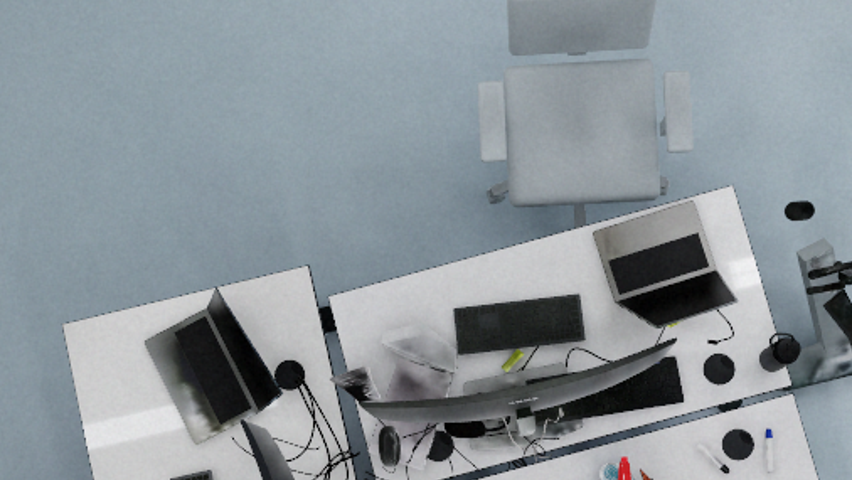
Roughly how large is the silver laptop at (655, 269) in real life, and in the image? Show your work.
Real size ≈ 30.4 cm
Endpoints: (609, 285), (710, 252)
Size in pixels = √((710 − 609)² + (285 − 252)²) = 106 px
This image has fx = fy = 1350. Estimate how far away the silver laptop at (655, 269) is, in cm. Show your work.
Distance from the camera = focal length × real size ÷ size in pixels = 1350 × 30.4 ÷ 106 = 387.2 cm
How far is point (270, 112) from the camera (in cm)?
480.0
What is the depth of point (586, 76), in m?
4.274
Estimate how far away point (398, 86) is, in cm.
478.1
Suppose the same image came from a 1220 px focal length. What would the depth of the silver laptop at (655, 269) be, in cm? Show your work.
Distance from the camera = focal length × real size ÷ size in pixels = 1220 × 30.4 ÷ 106 = 349.9 cm
